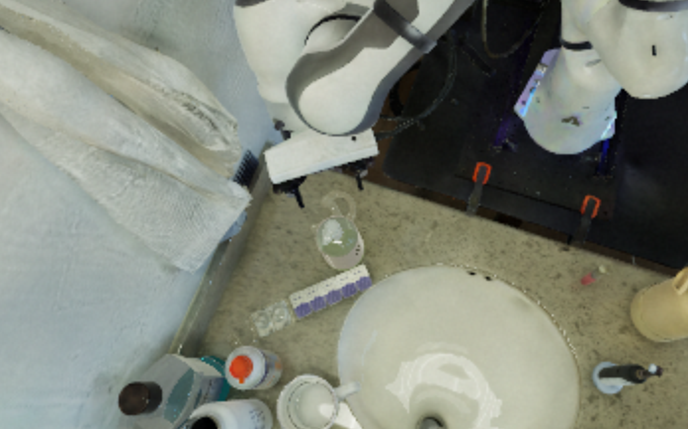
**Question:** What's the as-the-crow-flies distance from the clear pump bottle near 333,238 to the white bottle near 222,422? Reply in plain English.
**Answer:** Looks like 12.1 in.

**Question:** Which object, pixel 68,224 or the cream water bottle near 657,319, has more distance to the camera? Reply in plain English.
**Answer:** The cream water bottle near 657,319, by depth.

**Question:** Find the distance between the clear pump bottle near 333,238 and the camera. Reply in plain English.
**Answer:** 36.1 in, roughly.

